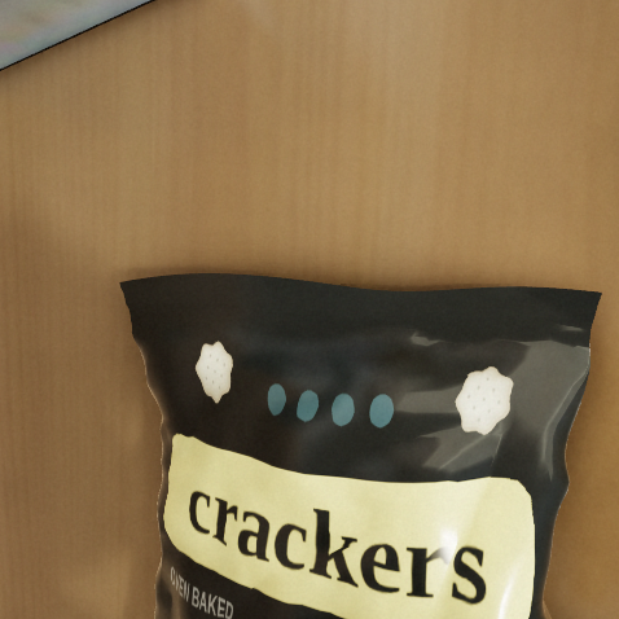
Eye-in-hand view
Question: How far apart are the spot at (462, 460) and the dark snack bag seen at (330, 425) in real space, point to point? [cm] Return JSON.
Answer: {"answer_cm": 2.8}

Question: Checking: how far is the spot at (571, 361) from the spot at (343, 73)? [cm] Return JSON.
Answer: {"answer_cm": 8.8}

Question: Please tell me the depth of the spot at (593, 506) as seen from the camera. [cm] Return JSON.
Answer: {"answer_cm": 10.5}

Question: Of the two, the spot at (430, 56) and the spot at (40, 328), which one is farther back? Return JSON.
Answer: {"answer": "spot at (40, 328)"}

